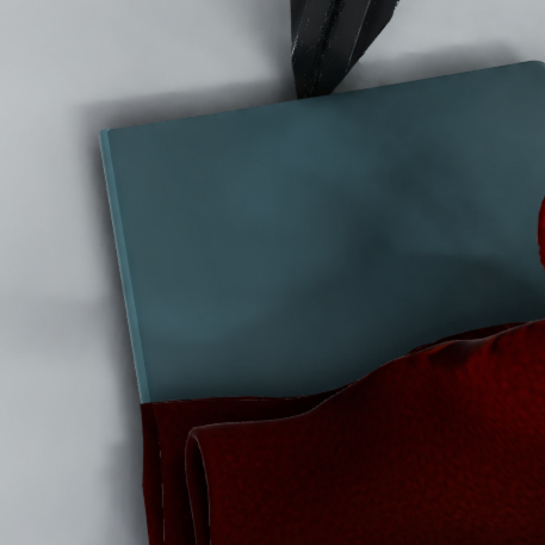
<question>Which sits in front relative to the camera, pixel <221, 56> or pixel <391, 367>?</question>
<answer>pixel <391, 367></answer>
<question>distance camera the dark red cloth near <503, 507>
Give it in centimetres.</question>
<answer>37.0</answer>
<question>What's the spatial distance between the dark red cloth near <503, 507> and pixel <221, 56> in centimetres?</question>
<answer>17.9</answer>
